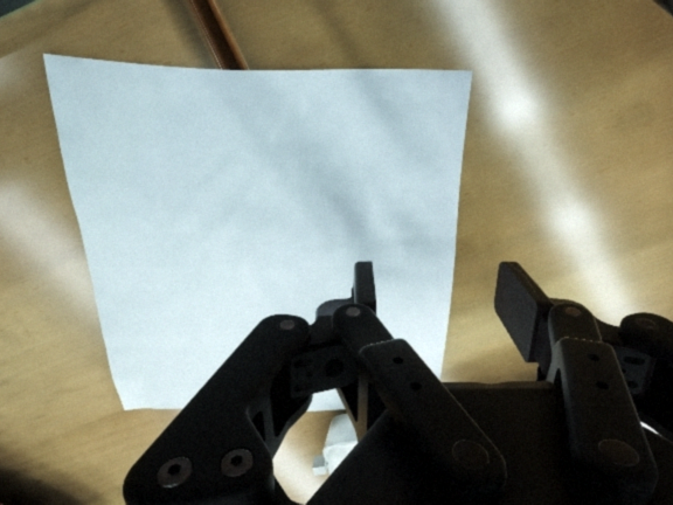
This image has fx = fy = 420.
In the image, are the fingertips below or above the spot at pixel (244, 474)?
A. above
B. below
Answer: A. above
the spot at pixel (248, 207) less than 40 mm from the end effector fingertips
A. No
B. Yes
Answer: A. No
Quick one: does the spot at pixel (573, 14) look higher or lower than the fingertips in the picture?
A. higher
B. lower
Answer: A. higher
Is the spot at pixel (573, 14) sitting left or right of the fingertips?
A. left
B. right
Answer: B. right
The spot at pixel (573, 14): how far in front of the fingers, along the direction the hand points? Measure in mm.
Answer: 23 mm
